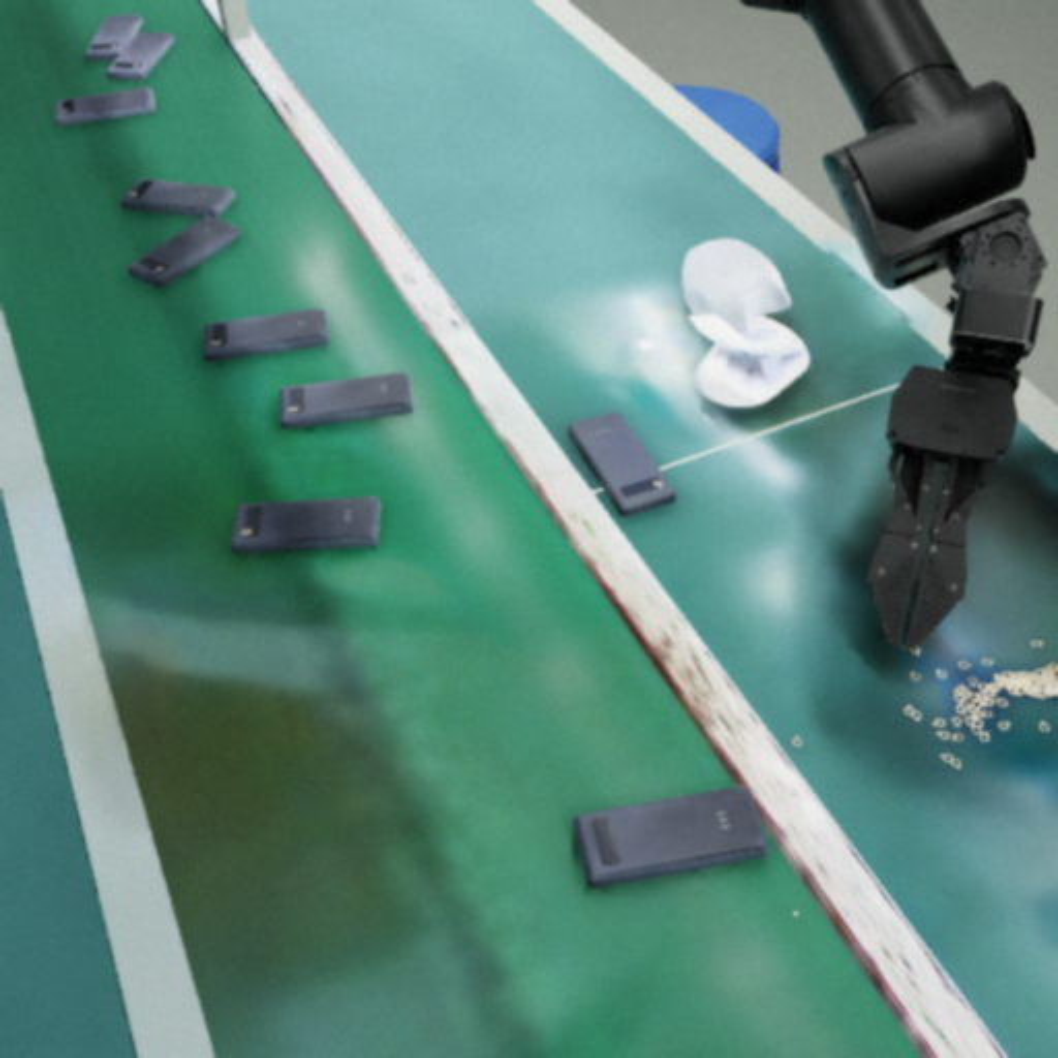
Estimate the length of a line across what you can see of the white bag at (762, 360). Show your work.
Actual size ≈ 9.4 cm
Endpoints: (702, 360), (809, 360)
Size in pixels = 809 - 702 = 107 px
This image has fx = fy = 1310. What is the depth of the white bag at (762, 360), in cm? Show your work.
Distance = focal length · actual size / size in pixels = 1310 · 9.4 / 107 = 115.1 cm
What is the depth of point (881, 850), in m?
0.799
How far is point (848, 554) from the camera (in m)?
0.979
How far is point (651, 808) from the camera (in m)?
0.816
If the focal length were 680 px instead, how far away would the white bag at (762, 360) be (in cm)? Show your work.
Distance = focal length · actual size / size in pixels = 680 · 9.4 / 107 = 59.7 cm
